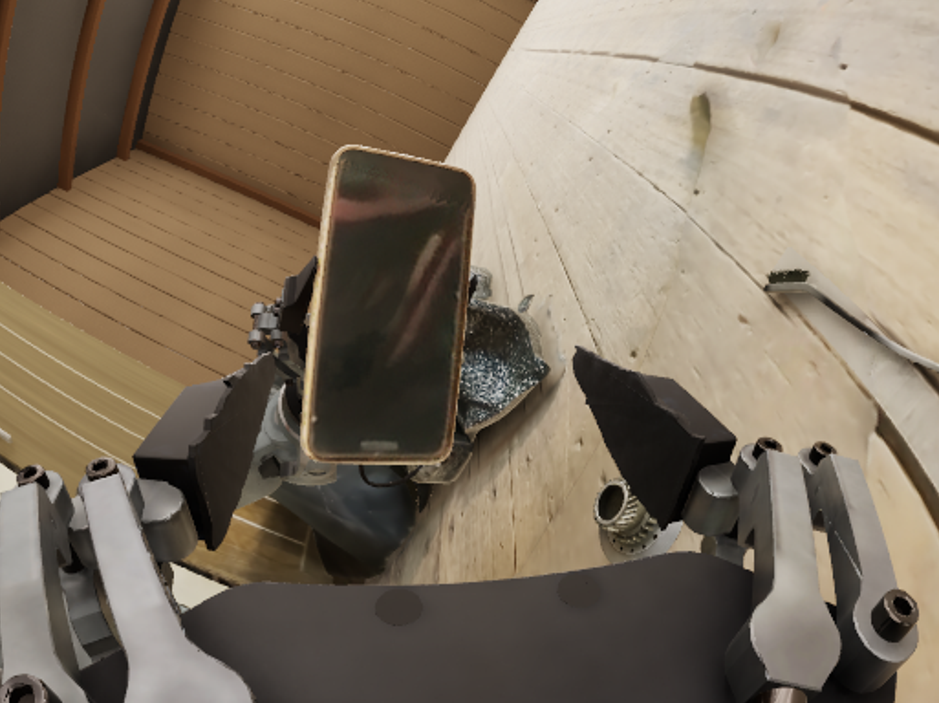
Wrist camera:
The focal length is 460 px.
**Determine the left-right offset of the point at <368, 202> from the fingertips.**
About 2.0 cm left, I think.

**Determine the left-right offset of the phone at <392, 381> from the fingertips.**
About 0.9 cm left, I think.

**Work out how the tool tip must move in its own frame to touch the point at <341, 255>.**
You'd move 3.2 cm left, 1.1 cm up and 8.9 cm forward.

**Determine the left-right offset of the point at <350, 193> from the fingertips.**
About 2.8 cm left, I think.

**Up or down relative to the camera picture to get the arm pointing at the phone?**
Needs to go down.

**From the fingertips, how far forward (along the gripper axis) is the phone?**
7.6 cm ahead.

